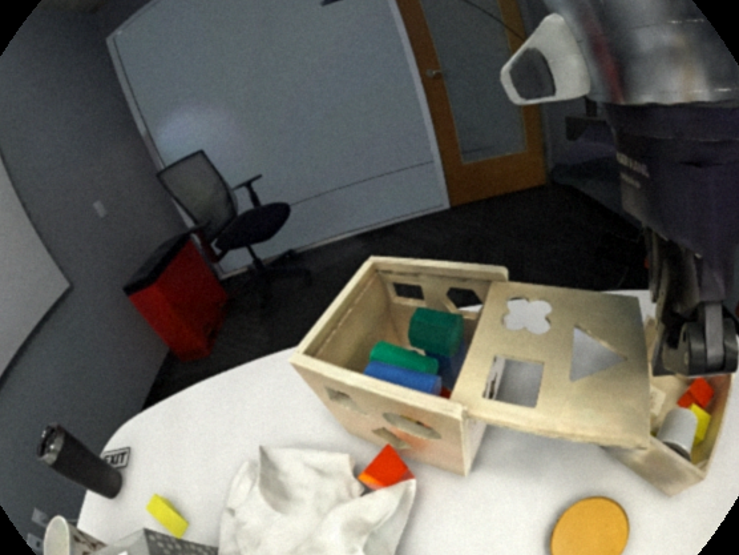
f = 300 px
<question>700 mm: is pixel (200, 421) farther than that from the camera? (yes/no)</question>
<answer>no</answer>
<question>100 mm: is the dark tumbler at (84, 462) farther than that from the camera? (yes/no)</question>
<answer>yes</answer>
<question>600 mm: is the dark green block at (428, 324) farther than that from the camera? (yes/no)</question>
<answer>no</answer>
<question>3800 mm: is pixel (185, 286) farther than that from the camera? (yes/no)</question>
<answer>no</answer>
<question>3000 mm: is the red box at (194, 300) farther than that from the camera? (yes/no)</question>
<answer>no</answer>
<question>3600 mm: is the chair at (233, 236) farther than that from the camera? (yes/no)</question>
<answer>no</answer>
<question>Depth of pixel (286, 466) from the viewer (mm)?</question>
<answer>around 237 mm</answer>
